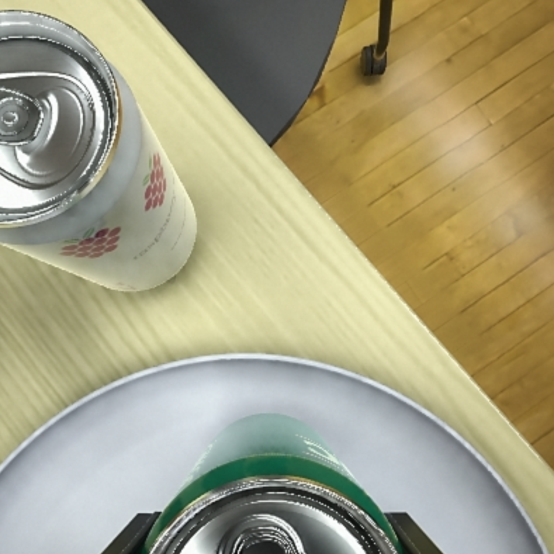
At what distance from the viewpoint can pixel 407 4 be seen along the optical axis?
3.416 feet

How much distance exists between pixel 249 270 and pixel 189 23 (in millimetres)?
460

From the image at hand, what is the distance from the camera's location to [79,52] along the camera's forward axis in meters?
0.119

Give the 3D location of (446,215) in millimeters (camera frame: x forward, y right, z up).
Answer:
(961, 355, 126)

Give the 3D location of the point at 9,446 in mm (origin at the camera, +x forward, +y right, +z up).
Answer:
(197, -120, -76)

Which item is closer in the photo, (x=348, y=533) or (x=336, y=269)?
(x=348, y=533)

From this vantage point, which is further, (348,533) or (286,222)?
(286,222)

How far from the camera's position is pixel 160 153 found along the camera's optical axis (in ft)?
0.472

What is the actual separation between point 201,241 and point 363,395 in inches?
4.00

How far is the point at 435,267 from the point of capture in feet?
3.090

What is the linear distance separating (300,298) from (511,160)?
949mm

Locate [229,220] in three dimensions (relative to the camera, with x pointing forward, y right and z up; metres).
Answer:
(0.215, -0.022, 0.026)

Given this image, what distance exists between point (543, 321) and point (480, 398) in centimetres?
85.6

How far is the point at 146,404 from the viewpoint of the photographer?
193mm

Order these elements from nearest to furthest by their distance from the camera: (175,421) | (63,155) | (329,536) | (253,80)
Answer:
(329,536)
(63,155)
(175,421)
(253,80)

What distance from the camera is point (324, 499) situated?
88mm

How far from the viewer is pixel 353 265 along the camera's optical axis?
0.695 ft

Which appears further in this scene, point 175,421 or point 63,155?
point 175,421

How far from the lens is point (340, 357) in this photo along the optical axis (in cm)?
20.4

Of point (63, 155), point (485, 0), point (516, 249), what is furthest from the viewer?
point (485, 0)

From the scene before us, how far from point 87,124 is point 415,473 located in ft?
0.591

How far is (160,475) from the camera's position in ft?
0.627

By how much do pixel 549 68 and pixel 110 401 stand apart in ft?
3.858
